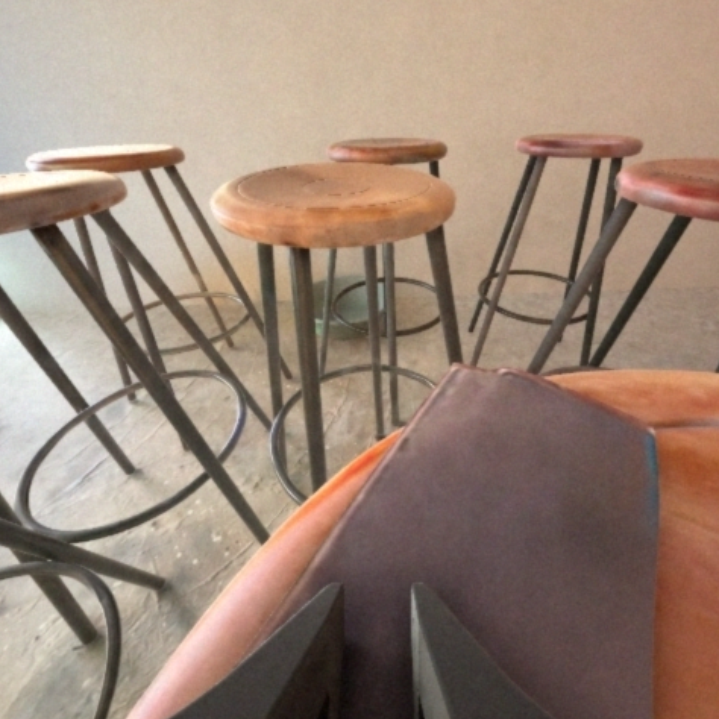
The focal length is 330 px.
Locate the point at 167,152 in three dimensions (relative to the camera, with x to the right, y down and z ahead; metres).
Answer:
(-0.439, -0.495, 0.798)

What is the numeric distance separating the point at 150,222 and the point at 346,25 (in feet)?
3.838

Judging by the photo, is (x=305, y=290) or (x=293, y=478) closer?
(x=305, y=290)

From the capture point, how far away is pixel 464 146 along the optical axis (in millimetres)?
1299

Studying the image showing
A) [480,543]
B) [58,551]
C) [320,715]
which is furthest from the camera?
[58,551]

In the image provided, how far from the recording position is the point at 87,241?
0.949 meters

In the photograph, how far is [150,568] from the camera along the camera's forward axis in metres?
0.837

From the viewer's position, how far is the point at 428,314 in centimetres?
160.6

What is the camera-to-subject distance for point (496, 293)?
972 mm

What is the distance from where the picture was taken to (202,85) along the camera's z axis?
4.113 feet

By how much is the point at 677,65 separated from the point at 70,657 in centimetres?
249.6

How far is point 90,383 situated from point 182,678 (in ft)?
5.426

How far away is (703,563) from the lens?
71mm

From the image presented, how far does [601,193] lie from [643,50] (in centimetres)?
50.2

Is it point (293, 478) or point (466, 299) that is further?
point (466, 299)

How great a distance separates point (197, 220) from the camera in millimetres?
903

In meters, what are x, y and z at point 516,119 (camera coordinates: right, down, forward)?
(0.662, -0.997, 1.223)
